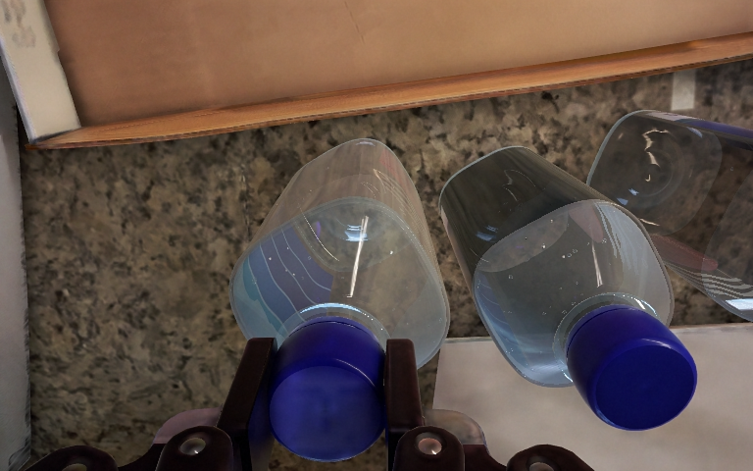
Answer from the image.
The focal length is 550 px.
Operator: Which way is the water bottle at (509, 258) from the fingertips, left or right, and how far?
A. 5.6 cm to the right
B. 5.6 cm to the left
Robot: A
Operator: How far ahead along the tool axis is the water bottle at (509, 258) from the TCP?
A. 1.3 cm
B. 4.7 cm
C. 2.5 cm
D. 8.9 cm
Robot: B
Operator: How big a vertical shift, in the gripper's own frame, aims the gripper at the water bottle at (509, 258) (cm)?
Robot: 1.2 cm up
